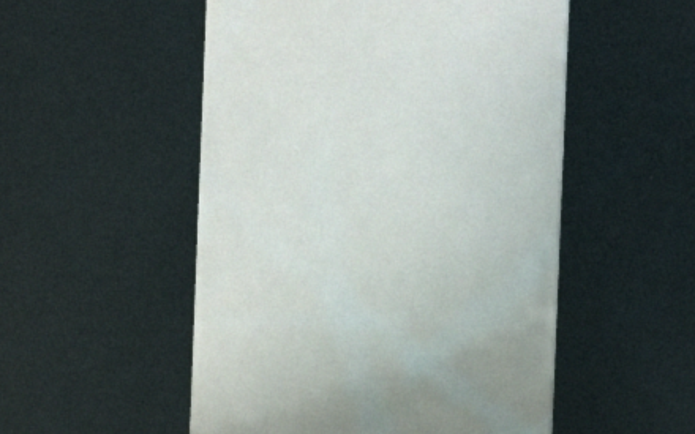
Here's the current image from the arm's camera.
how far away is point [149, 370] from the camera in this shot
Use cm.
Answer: 20.0 centimetres.
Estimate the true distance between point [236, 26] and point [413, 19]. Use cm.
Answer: 2.9 centimetres.
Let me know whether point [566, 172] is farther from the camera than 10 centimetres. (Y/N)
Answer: Y.
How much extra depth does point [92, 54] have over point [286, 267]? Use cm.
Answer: 12.2 centimetres.
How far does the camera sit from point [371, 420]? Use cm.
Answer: 8.5 centimetres.
